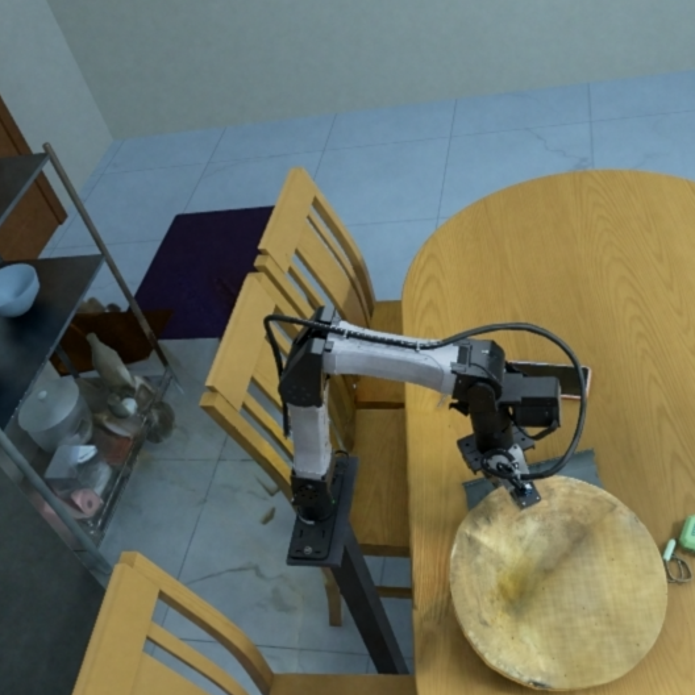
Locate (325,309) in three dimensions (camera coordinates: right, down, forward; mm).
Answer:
(-30, -52, 1133)

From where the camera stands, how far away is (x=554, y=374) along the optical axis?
61.55 inches

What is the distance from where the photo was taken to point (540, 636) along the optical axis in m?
1.153

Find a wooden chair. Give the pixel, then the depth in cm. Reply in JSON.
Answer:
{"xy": [146, 693], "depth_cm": 125.7}

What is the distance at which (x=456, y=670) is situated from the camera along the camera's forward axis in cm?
121.8

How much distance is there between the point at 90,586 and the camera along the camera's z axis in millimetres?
2052

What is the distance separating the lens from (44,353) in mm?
2173

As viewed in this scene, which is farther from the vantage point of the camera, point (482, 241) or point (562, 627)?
point (482, 241)

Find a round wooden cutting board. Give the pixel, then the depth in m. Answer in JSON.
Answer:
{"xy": [607, 582], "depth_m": 1.174}

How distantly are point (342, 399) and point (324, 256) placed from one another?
361mm

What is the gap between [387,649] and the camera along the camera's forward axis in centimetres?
179.1

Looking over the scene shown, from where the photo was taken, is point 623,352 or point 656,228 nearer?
point 623,352

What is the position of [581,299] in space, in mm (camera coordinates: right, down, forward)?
(485, -100, 1702)

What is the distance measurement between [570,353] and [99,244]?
1683 millimetres

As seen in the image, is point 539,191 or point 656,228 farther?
point 539,191

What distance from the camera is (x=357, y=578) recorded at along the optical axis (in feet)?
5.176

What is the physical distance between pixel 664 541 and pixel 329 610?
1.021m

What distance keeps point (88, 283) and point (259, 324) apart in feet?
2.841

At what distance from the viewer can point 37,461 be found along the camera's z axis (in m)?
2.669
